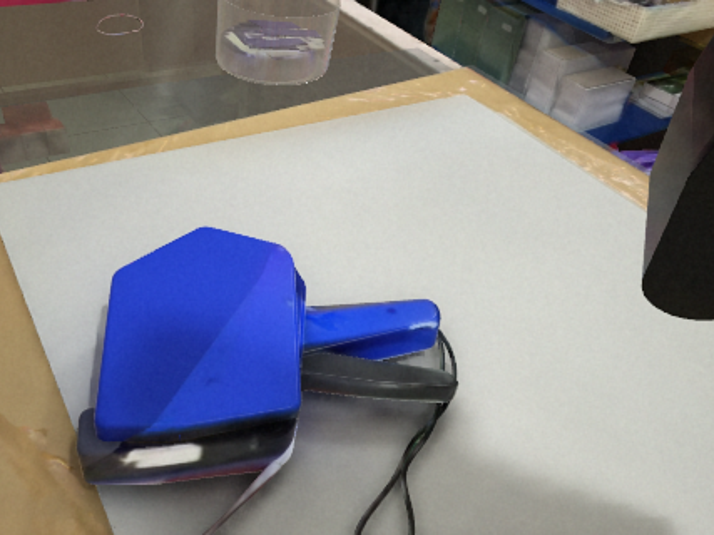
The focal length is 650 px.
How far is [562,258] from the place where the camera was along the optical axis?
49.7 centimetres

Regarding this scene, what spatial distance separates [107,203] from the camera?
0.477m

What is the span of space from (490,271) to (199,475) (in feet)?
0.845

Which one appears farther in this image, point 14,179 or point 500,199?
point 500,199

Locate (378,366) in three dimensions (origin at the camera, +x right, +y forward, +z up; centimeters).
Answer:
(1.2, 35.3, -5.4)

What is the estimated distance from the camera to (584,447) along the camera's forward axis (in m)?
0.361

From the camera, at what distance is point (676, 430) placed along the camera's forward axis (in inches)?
14.94

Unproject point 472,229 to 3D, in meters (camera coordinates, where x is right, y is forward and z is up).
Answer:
(0.091, 0.511, 0.030)

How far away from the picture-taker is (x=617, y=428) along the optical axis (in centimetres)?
37.5

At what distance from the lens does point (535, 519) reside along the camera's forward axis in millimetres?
323

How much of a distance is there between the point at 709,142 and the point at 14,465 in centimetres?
32.2

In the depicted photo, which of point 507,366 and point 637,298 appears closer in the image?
point 507,366

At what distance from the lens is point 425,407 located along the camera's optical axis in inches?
14.50

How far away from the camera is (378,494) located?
32.2cm

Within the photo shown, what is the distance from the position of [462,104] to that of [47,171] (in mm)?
413

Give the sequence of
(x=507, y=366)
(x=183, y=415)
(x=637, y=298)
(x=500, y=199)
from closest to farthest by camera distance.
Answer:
(x=183, y=415) → (x=507, y=366) → (x=637, y=298) → (x=500, y=199)

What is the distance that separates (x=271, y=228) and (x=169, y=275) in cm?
13.0
